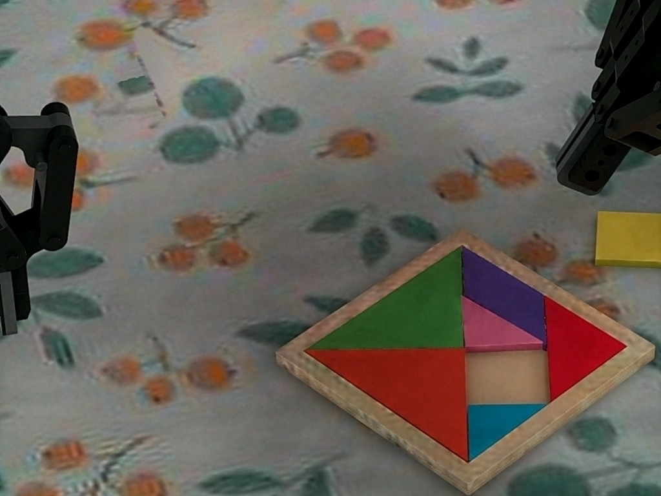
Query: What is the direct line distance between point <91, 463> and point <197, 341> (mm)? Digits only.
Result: 87
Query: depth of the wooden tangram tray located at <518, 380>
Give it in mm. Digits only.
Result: 1134
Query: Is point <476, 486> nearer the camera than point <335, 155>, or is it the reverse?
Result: point <476, 486>
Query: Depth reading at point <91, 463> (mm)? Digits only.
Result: 1109
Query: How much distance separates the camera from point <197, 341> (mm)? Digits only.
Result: 1166
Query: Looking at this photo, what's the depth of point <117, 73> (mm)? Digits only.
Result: 1328
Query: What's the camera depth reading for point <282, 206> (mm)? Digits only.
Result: 1238
